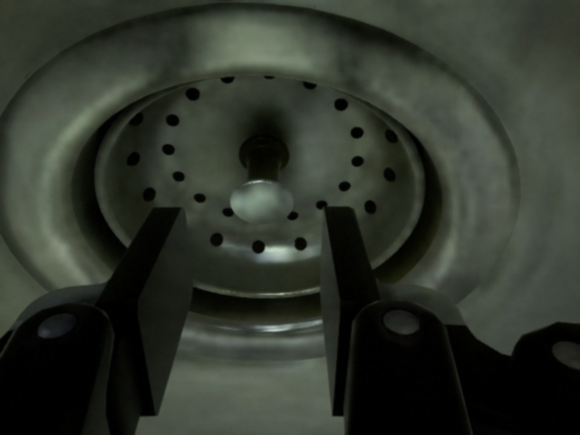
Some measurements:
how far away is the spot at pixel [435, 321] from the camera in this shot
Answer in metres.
0.062 metres
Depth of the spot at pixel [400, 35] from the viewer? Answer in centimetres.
7.8 centimetres
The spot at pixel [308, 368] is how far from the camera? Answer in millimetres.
161 millimetres
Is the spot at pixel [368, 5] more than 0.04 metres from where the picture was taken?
yep
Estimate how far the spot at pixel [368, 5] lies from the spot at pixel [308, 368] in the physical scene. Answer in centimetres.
11.8 centimetres
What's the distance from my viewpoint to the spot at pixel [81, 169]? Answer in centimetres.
11.5 centimetres
